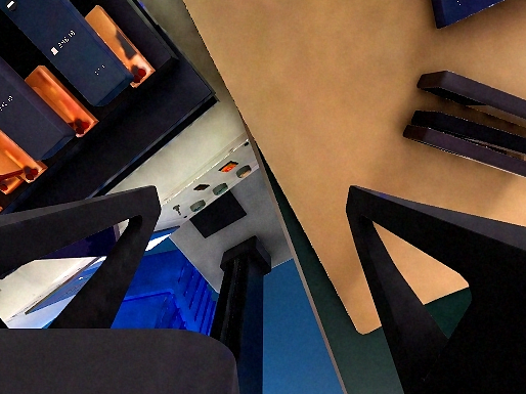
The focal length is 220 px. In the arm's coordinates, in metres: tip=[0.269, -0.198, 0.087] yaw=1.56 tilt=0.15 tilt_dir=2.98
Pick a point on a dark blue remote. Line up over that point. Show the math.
Dark blue remote: at (60, 22)
Going straight down, the gripper lands at: (259, 144)
Gap right in the picture ≈ -0.125 m
Gap up in the picture ≈ 0.092 m
Picture right, in the arm's axes = (cos(yaw), sin(yaw)) = (cos(1.56), sin(1.56)) = (0.011, 1.000)
Picture up, in the arm's axes = (-sin(yaw), cos(yaw)) = (-1.000, 0.011)
Move = gap right × picture right + gap up × picture up = -0.125 × (0.011, 1.000) + 0.092 × (-1.000, 0.011) = (-0.093, -0.124) m
Target = tip + move = (0.269, -0.198) + (-0.093, -0.124) = (0.176, -0.322) m
Length of the move = √((-0.093)² + (-0.124)²) = 0.155 m
Lined up to begin with (within 0.02 m)? 0.155 ≥ 0.02, so no
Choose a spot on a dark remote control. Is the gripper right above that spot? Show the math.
Dark remote control: at (481, 158)
Going straight down, the gripper lands at: (259, 144)
Gap right in the picture ≈ 0.217 m
Gap up in the picture ≈ -0.012 m
Picture right, in the arm's axes = (cos(yaw), sin(yaw)) = (cos(1.56), sin(1.56)) = (0.011, 1.000)
Picture up, in the arm's axes = (-sin(yaw), cos(yaw)) = (-1.000, 0.011)
Move = gap right × picture right + gap up × picture up = 0.217 × (0.011, 1.000) + (-0.012) × (-1.000, 0.011) = (0.014, 0.217) m
Target = tip + move = (0.269, -0.198) + (0.014, 0.217) = (0.283, 0.019) m
Length of the move = √(0.014² + 0.217²) = 0.217 m
Lined up (within 0.02 m)? 0.217 ≥ 0.02, so no
